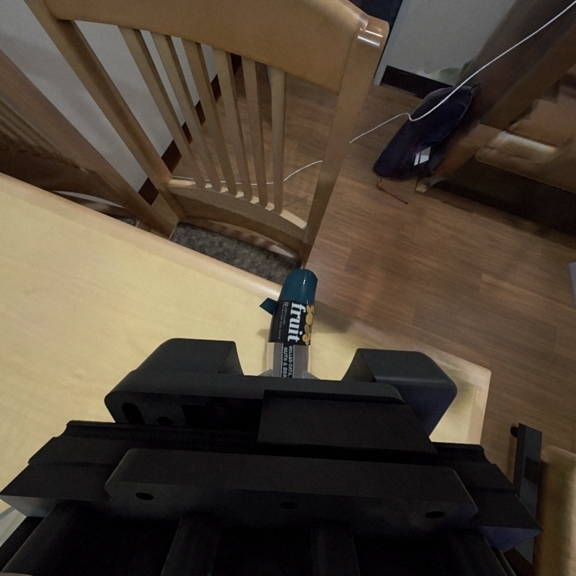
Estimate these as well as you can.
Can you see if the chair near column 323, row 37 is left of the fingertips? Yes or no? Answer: No
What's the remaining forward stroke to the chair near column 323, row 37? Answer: Roughly 17.7 cm
